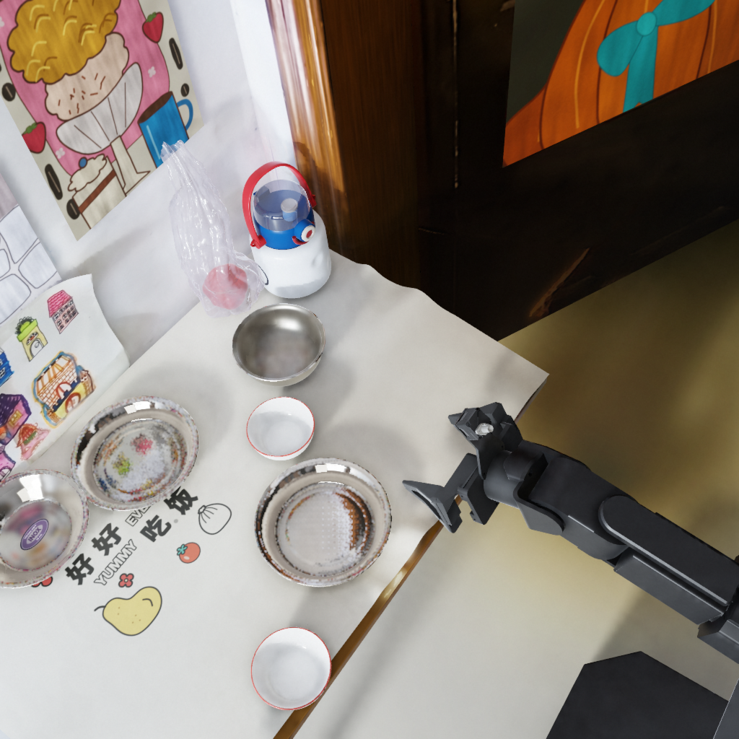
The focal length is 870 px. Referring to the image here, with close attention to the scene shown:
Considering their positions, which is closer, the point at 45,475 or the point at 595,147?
the point at 45,475

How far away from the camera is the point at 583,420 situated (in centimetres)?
177.9

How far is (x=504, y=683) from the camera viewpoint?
1.508 m

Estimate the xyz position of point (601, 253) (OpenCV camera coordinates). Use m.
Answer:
(0.488, -0.244, 1.832)

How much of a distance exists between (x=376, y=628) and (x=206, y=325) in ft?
2.250

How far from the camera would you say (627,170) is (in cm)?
164.6

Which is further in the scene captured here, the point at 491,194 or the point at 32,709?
the point at 491,194

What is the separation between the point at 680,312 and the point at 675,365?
5.65 inches

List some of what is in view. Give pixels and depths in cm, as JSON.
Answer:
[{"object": "grey steel bowl", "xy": [291, 333], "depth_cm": 118.2}, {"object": "silver steel plate", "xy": [302, 510], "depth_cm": 104.6}, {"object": "clear plastic bag", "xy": [238, 285], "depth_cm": 113.2}, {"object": "white bowl", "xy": [297, 665], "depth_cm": 94.3}]

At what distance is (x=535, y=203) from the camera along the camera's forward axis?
5.166 feet

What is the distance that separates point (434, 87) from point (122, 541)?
0.747m

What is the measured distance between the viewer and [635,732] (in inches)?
48.48

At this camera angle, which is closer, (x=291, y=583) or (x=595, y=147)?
(x=291, y=583)

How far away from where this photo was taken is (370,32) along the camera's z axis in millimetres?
1062

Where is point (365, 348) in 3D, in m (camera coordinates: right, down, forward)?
(-0.005, -0.028, 1.171)

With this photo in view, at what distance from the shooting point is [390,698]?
1.507 meters

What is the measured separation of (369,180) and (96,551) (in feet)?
2.026

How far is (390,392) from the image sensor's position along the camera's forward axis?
1131mm
